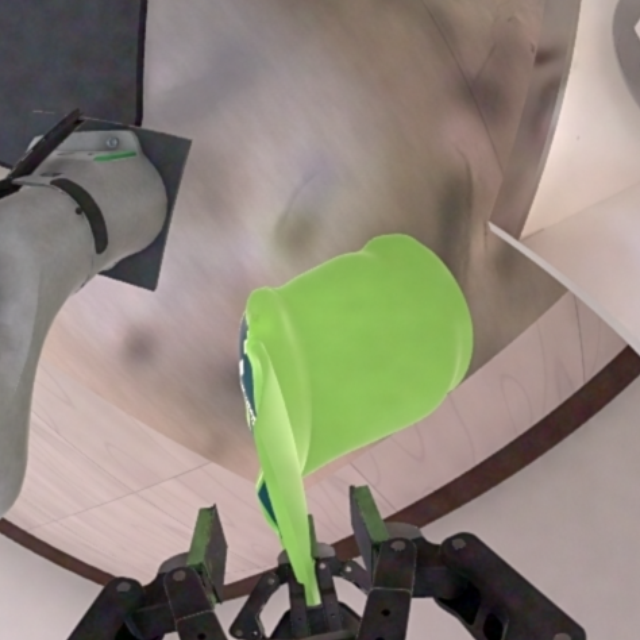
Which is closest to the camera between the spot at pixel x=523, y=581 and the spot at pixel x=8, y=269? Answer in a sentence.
In the comparison between the spot at pixel x=523, y=581 and the spot at pixel x=8, y=269, the closer to the camera is the spot at pixel x=523, y=581.

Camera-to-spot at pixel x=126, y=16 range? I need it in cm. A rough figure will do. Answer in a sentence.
Along the camera's viewing axis, the spot at pixel x=126, y=16 is 34 cm out.

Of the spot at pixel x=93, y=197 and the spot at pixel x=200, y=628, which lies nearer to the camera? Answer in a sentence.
For the spot at pixel x=93, y=197 versus the spot at pixel x=200, y=628, closer to the camera is the spot at pixel x=200, y=628.

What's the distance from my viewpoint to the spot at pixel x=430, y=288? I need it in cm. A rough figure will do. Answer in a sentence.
The spot at pixel x=430, y=288 sits 43 cm from the camera.

